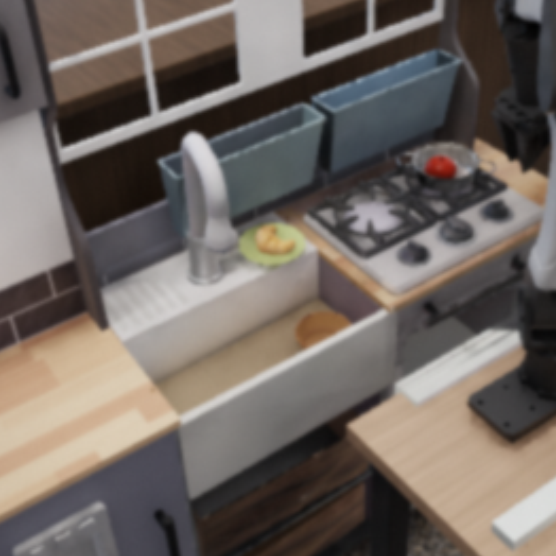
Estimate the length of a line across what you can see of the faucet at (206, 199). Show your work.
True size ≈ 14.4 cm
Edge pixels: (196, 133), (214, 250)
Size in the image = sqrt((214 - 196)^2 + (250 - 133)^2) = 118 px
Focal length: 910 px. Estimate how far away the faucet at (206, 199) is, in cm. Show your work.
Distance from the camera = focal length * true size / size in the image = 910 * 14.4 / 118 = 111.1 cm
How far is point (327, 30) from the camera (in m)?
1.47
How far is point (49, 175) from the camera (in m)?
1.10
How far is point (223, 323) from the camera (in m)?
1.29
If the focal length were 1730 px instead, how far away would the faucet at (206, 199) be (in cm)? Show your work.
Distance from the camera = focal length * true size / size in the image = 1730 * 14.4 / 118 = 211.1 cm
